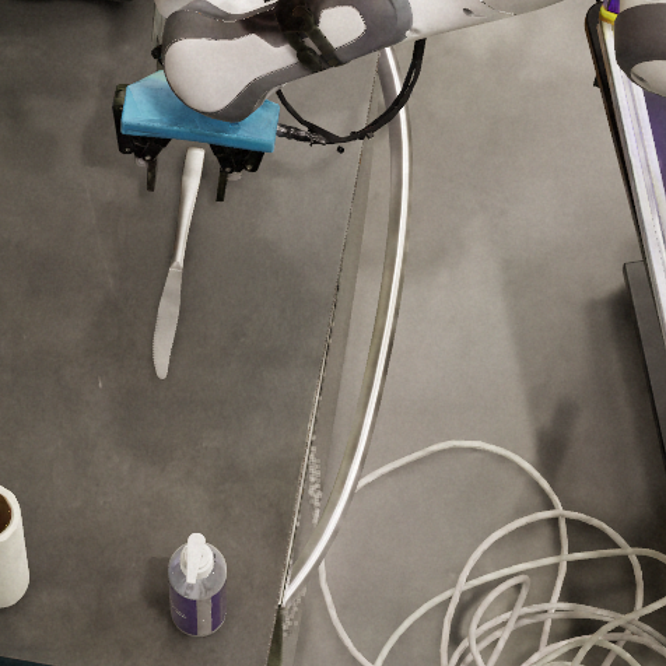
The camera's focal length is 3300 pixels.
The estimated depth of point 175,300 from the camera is 9.5 feet.
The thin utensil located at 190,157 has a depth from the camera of 9.7 feet.
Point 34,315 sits 9.5 feet from the camera.
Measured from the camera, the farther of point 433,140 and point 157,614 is point 433,140.
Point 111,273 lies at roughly 9.6 feet from the camera.
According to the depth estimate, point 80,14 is 9.8 feet from the camera.
